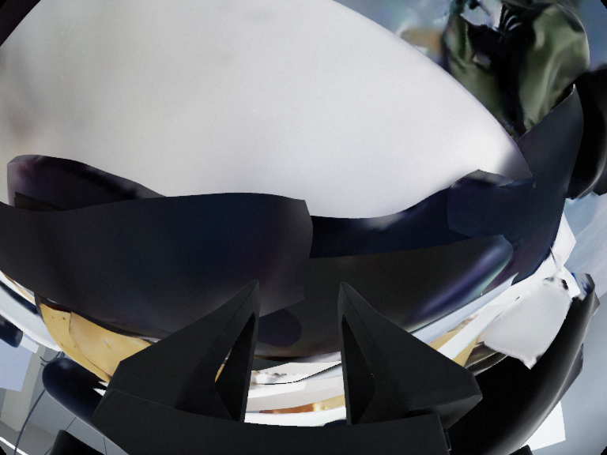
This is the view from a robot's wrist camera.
**Question:** How distant is the long white strip at x=446, y=323 from the spot at x=471, y=63?
(1) 864 mm (2) 1592 mm
**Answer:** (1)

**Question:** Say the depth of the long white strip at x=446, y=323.
(1) 242 mm (2) 459 mm (3) 68 mm (4) 128 mm
**Answer:** (4)

**Question:** please estimate depth for the spot at x=514, y=184
(1) 108 mm (2) 71 mm
**Answer:** (1)

**Question:** How far from the camera would you say the spot at x=299, y=245 is?
(1) 268 mm (2) 126 mm (3) 59 mm
**Answer:** (2)

**Question:** Looking at this photo, is the spot at x=479, y=221 or the spot at x=471, y=63 farther from where the picture was taken?
(1) the spot at x=471, y=63 (2) the spot at x=479, y=221
**Answer:** (1)

**Question:** Of the spot at x=426, y=202 and the spot at x=462, y=272, which has the smaller depth?
(1) the spot at x=462, y=272 (2) the spot at x=426, y=202
**Answer:** (2)

**Question:** Checking: how far is the spot at x=561, y=194 from my camera right now?
(1) 185 mm (2) 112 mm
**Answer:** (2)

